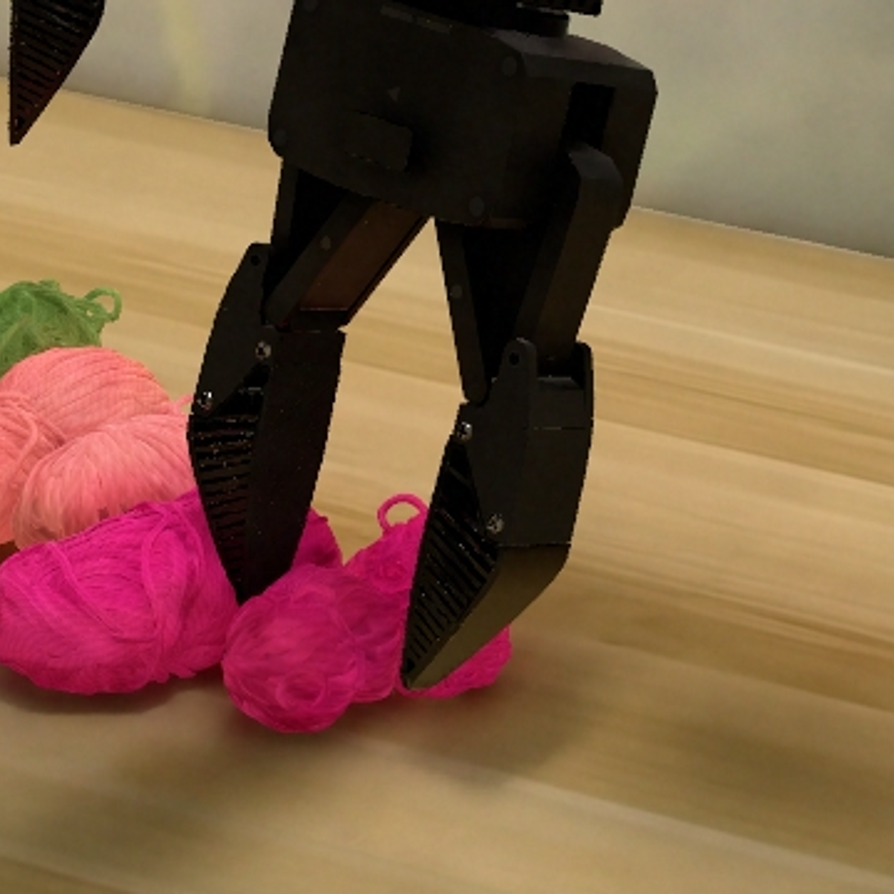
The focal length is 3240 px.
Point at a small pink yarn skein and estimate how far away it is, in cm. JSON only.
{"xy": [304, 679], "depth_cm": 83.5}
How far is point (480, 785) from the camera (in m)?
0.83
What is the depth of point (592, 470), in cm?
100.8
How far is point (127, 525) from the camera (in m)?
0.87
